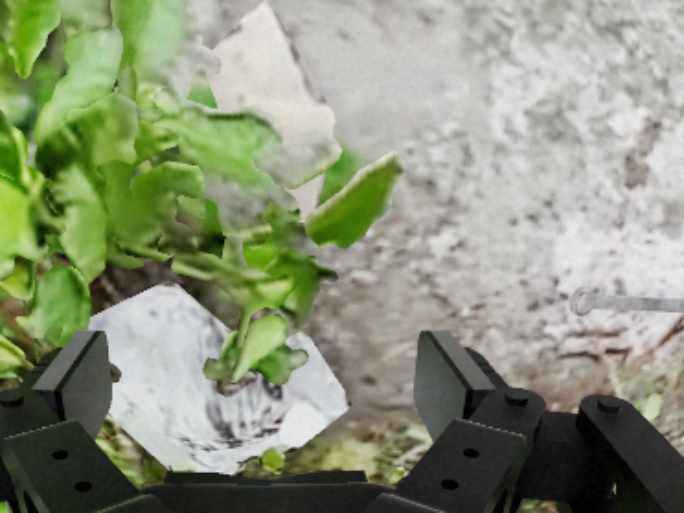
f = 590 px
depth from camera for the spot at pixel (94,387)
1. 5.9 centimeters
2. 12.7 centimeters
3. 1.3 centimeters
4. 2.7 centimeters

2.

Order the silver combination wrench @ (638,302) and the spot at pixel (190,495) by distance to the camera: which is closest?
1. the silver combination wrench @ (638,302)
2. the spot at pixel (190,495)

2.

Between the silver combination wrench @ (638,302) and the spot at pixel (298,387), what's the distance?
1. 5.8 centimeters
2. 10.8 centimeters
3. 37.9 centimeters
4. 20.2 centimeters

4.

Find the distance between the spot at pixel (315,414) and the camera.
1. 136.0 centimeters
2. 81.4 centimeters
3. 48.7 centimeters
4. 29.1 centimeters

4.

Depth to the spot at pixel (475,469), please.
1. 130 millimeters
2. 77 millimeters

2.

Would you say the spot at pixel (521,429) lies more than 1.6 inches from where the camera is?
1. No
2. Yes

2.

